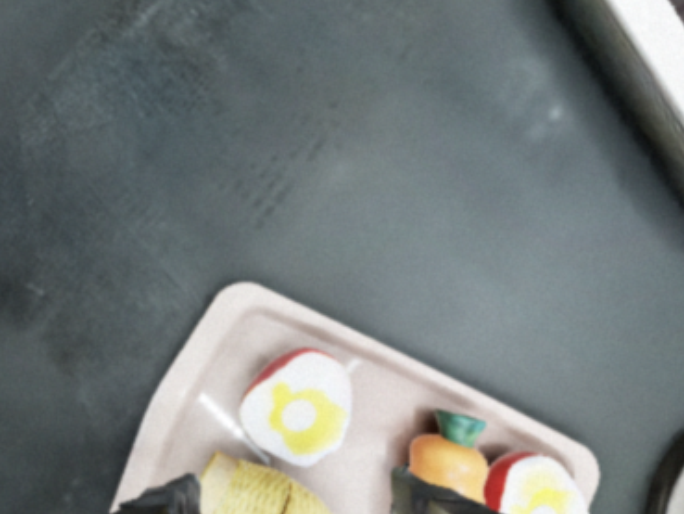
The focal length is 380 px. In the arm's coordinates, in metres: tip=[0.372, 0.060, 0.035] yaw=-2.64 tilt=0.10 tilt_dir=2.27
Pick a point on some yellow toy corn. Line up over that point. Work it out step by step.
Yellow toy corn: pixel (241, 487)
Where the gripper would land: (292, 430)
Offset right in the image ~ -0.022 m
Offset up in the image ~ -0.023 m
Image right, in the arm's axes = (cos(yaw), sin(yaw)) = (cos(-2.64), sin(-2.64)) = (-0.877, -0.481)
Image up, in the arm's axes = (-sin(yaw), cos(yaw)) = (0.481, -0.877)
Move = offset right * image right + offset up * image up = -0.022 * (-0.877, -0.481) + (-0.023) * (0.481, -0.877) = (0.008, 0.031) m
Goal = tip + move = (0.372, 0.060) + (0.008, 0.031) = (0.380, 0.091) m
Distance to move = sqrt(0.008**2 + 0.031**2) = 0.032 m
Lined up to begin with (within 0.02 m)? 0.032 >= 0.02, so no
